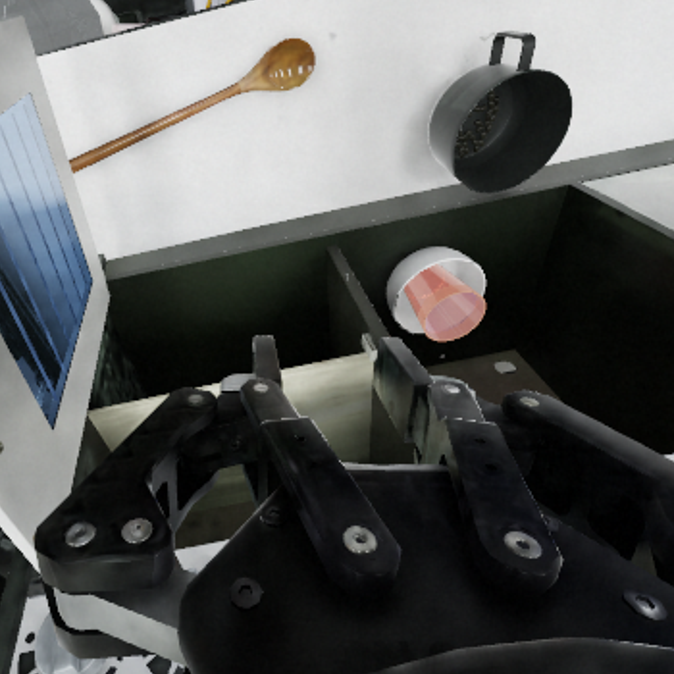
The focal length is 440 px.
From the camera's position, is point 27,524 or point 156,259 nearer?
point 27,524

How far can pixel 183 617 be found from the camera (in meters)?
0.063

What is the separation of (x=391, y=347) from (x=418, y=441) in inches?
1.38

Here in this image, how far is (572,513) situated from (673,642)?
1.86 inches

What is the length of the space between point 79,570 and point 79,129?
1.745 feet

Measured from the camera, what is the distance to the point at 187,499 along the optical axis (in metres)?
0.108

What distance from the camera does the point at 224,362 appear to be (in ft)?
2.055

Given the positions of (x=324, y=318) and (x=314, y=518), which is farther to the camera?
(x=324, y=318)

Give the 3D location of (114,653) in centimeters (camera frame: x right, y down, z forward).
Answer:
(-4.2, 5.9, 7.5)

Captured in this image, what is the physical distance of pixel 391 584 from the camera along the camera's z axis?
2.84 inches

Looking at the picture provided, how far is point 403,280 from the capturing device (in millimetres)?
571

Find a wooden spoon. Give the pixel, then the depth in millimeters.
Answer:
(297, 62), 475 millimeters

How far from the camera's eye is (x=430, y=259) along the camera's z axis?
0.567 meters

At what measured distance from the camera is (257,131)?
0.514 meters

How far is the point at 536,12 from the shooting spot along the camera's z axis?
54.4cm

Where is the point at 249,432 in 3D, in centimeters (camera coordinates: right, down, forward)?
(-2.6, 2.6, 11.9)

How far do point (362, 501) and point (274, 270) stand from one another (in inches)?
19.44

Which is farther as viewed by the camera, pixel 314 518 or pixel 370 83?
pixel 370 83
